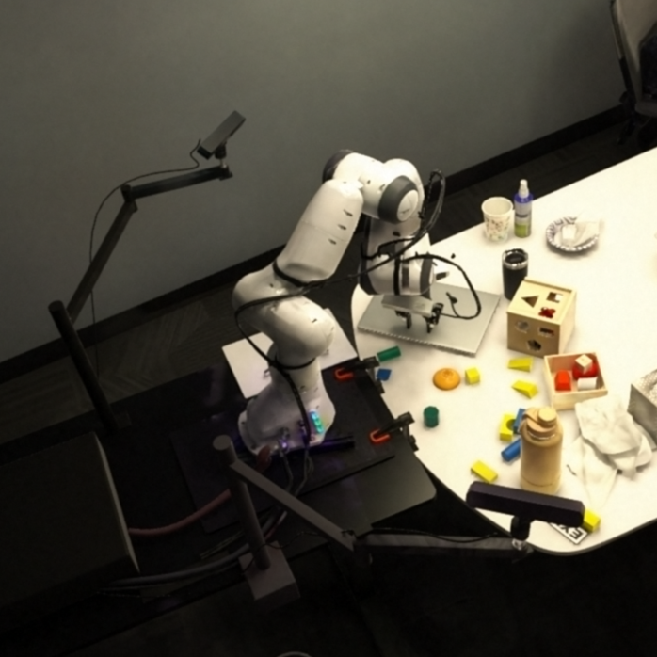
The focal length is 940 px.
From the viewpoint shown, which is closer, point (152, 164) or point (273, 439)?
point (273, 439)

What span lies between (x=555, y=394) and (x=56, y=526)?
1.197 metres

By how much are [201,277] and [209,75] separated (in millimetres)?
859

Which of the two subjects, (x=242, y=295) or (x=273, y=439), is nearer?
(x=242, y=295)

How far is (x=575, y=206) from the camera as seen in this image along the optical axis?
287.2cm

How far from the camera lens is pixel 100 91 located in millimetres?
3109

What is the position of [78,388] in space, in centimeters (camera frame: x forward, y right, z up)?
(358.0, -95.3, -22.8)

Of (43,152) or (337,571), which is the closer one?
(337,571)

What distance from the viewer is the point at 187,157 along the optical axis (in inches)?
134.36

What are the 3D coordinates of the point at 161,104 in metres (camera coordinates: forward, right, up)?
(3.236, -0.576, 0.774)

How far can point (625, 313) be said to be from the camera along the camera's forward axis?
253.2cm

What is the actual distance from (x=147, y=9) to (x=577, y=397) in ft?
6.002

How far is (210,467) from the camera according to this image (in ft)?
7.077

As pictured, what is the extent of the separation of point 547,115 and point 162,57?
1.785 m

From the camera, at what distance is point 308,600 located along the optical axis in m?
2.827

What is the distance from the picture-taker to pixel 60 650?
189.8cm

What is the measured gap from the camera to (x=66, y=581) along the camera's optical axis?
1907 mm
